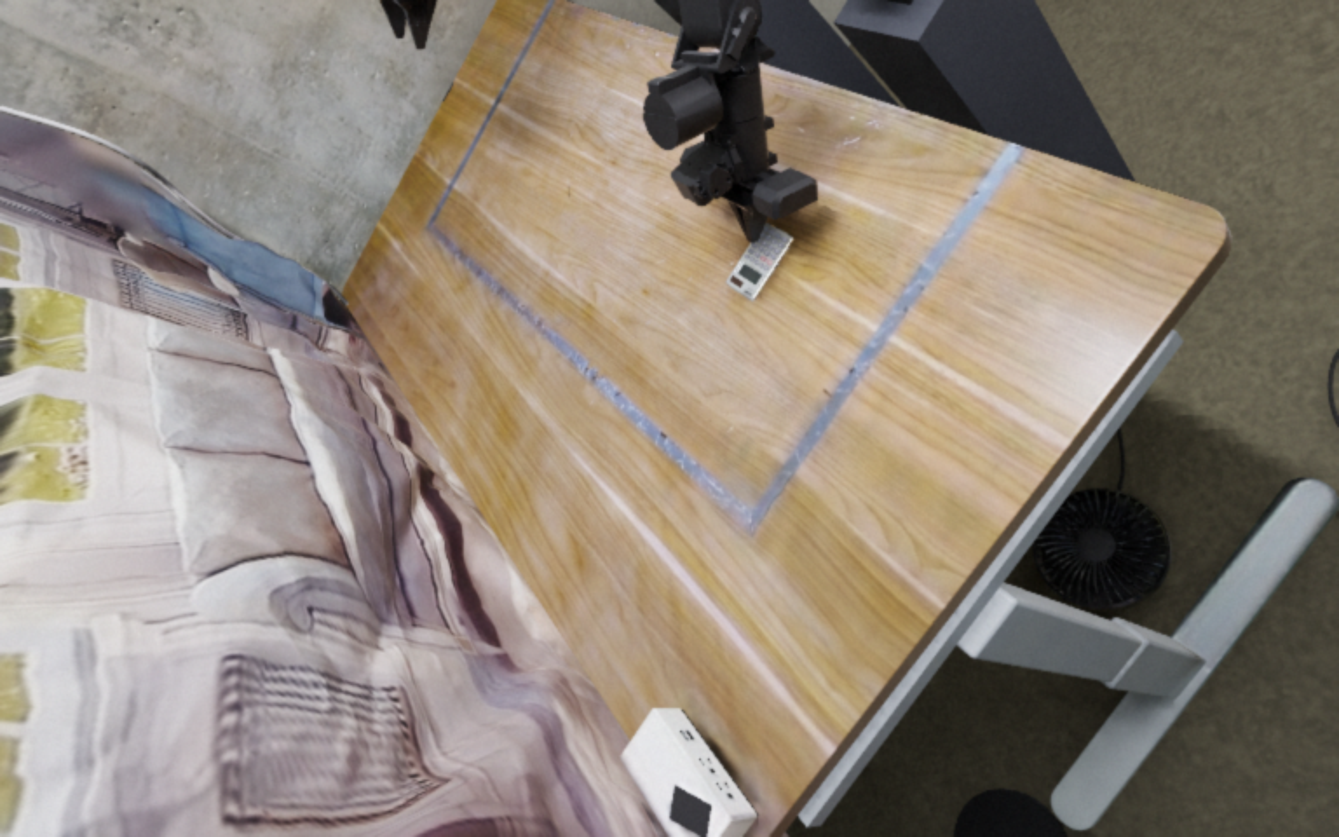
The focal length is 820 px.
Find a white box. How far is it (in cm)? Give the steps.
Position in the image: (666, 757)
Edge pixels: (650, 806), (718, 757)
Apparent size = sqrt((718 - 650)^2 + (806 - 757)^2) = 84 px
Actual size ≈ 8.2 cm
Distance from the camera = focal length * actual size / apparent size = 820 * 8.2 / 84 = 80.0 cm
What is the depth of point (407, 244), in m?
1.65
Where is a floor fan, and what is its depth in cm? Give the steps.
Position in the image: (1113, 558)
Edge pixels: (1068, 601), (1143, 502)
Apparent size = sqrt((1143 - 1068)^2 + (601 - 502)^2) = 124 px
Actual size ≈ 20.7 cm
Distance from the camera = focal length * actual size / apparent size = 820 * 20.7 / 124 = 136.9 cm
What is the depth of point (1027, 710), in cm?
145.5
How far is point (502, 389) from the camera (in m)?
1.28
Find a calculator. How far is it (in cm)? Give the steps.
Position in the image: (750, 286)
Edge pixels: (739, 292), (779, 230)
Apparent size = sqrt((779 - 739)^2 + (292 - 230)^2) = 74 px
Actual size ≈ 8.6 cm
Distance from the camera = focal length * actual size / apparent size = 820 * 8.6 / 74 = 95.3 cm
